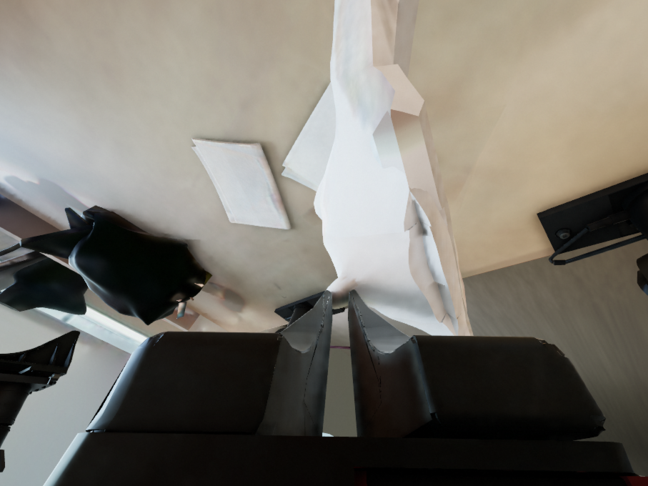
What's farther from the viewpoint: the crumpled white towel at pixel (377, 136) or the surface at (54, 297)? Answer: the surface at (54, 297)
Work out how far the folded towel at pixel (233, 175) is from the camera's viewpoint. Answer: 0.418 m
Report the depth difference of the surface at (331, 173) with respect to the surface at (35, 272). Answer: -0.776 m
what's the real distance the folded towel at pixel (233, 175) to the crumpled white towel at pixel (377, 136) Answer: 0.362 m
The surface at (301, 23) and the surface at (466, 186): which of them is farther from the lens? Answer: the surface at (466, 186)
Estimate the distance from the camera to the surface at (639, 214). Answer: 0.244 m
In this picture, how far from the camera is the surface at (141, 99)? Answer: 0.393 m
